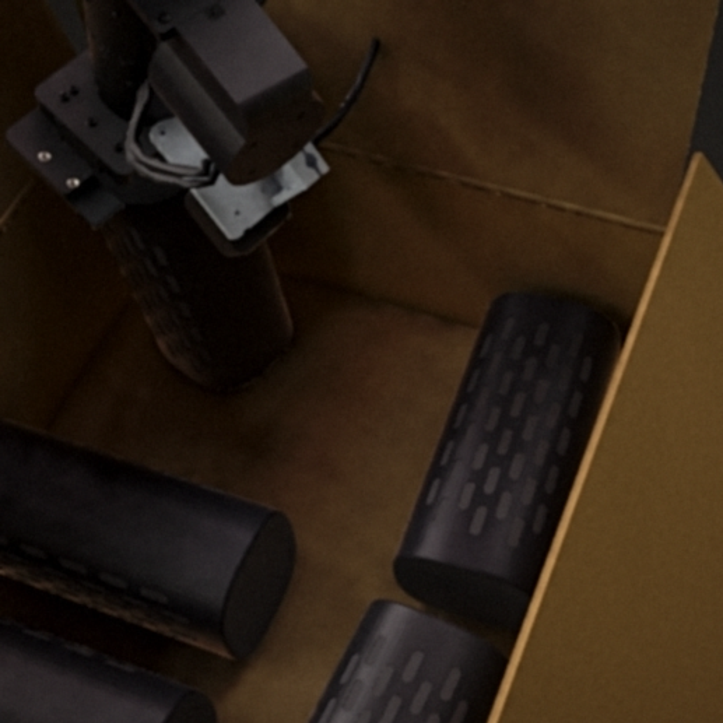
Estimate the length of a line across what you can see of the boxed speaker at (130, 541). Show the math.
Physical size: about 9.5 cm
Opposite edges: (107, 612), (155, 468)
Size in the image = sqrt((155 - 107)^2 + (612 - 468)^2) = 152 px
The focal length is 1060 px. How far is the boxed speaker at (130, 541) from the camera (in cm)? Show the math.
Distance from the camera = focal length * physical size / size in the image = 1060 * 9.5 / 152 = 66.2 cm
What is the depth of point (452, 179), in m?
0.675
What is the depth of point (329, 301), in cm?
82.4
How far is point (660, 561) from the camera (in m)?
0.521
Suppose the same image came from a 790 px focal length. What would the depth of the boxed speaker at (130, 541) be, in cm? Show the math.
Distance from the camera = focal length * physical size / size in the image = 790 * 9.5 / 152 = 49.4 cm
